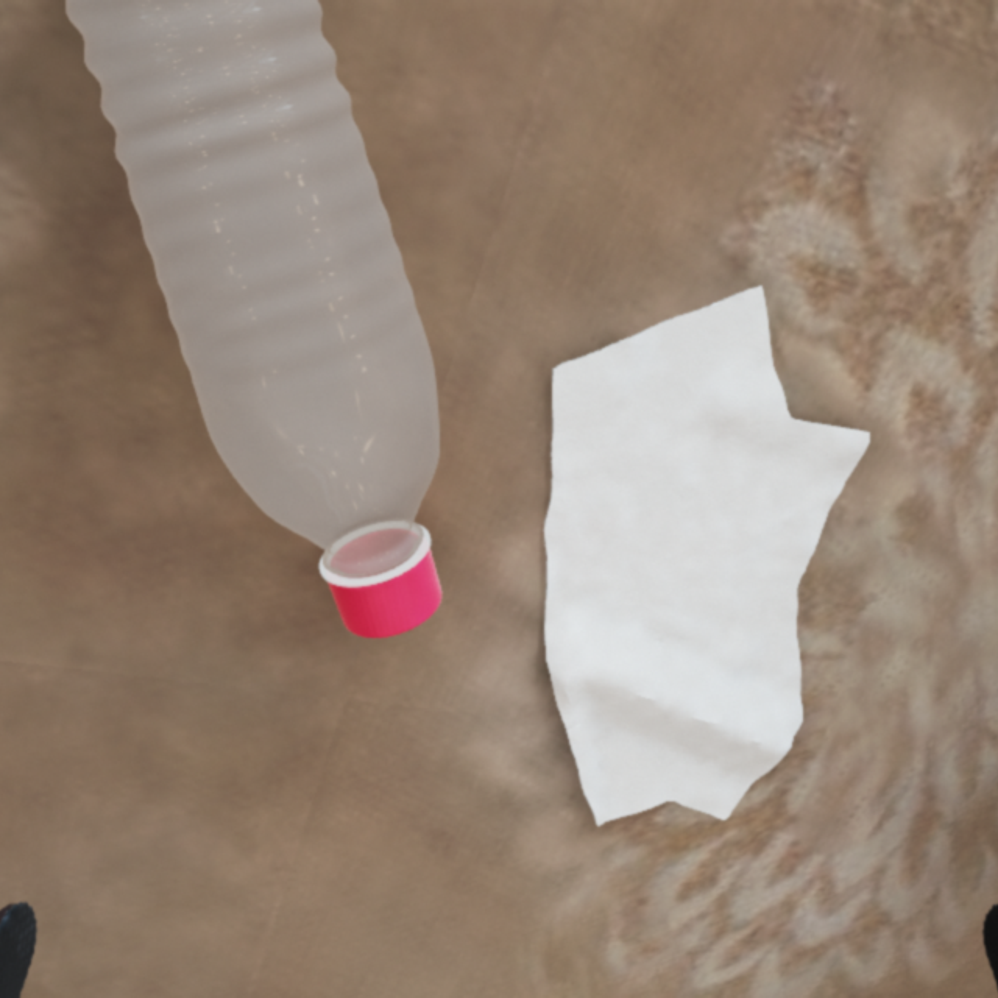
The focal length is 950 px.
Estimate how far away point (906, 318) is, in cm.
32.6
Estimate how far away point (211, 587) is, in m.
0.302
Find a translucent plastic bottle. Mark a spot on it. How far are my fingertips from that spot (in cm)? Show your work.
Where the fingertips would meet: at (510, 820), depth ~ 11.0 cm
Translucent plastic bottle: at (325, 456), depth ~ 22.7 cm
Forward = object depth - fingertip depth = 22.7 - 11.0 = 11.7 cm
Right of the fingertips ~ -4.4 cm
Down from the fingertips ~ -4.7 cm
Total distance = sqrt(forward**2 + right**2 + down**2) = sqrt(11.7**2 + (-4.4)**2 + (-4.7)**2) = 13.4 cm
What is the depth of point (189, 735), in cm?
32.4
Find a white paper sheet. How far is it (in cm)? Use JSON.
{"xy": [696, 470], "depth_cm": 32.9}
